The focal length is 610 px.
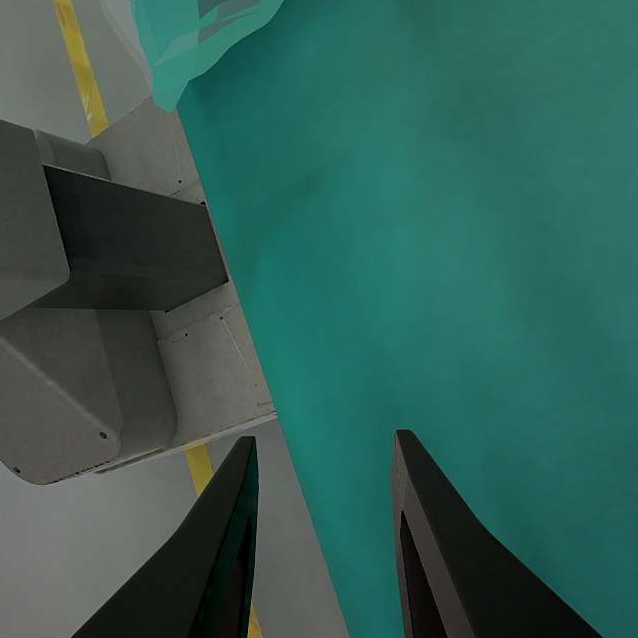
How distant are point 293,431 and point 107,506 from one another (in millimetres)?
1186

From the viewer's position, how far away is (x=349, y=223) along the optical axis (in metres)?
0.216

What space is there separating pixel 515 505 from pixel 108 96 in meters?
1.302

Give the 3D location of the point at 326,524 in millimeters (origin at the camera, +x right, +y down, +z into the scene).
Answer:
(3, 74, 221)

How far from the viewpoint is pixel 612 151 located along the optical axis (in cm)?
17.6

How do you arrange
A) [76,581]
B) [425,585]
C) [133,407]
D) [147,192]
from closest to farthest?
[425,585] → [147,192] → [133,407] → [76,581]

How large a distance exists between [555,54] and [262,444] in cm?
97.4

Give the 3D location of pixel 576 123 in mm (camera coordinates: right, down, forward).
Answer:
(76, -58, 181)

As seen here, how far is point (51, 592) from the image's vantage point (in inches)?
53.29

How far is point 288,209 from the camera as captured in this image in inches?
8.95

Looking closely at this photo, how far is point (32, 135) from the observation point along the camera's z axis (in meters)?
0.599

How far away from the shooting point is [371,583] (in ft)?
0.696

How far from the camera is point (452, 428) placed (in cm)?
19.9

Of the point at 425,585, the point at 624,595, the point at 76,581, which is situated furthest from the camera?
the point at 76,581

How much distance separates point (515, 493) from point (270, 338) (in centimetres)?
10.1

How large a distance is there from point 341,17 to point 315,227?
7.5 cm

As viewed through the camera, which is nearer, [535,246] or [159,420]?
[535,246]

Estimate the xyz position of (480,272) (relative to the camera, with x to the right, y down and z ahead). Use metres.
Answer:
(0.051, -0.015, 0.194)

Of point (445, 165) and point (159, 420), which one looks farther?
point (159, 420)

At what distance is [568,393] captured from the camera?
18.2cm

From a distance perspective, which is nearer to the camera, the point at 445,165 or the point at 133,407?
the point at 445,165

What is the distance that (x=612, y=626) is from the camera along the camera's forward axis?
177mm

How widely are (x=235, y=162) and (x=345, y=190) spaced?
50 mm
